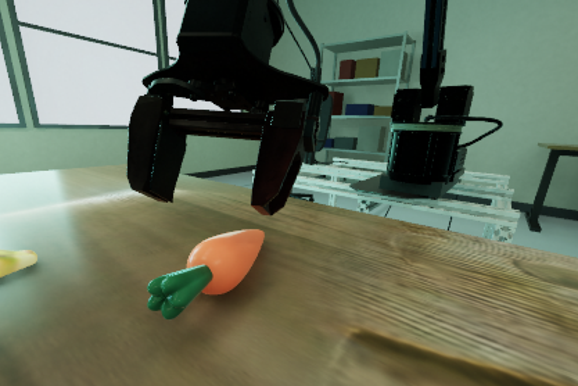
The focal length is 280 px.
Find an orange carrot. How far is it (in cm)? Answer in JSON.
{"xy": [226, 264], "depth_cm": 13.9}
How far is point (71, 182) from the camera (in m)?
0.40
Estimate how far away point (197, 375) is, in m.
0.10
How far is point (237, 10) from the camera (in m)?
0.12
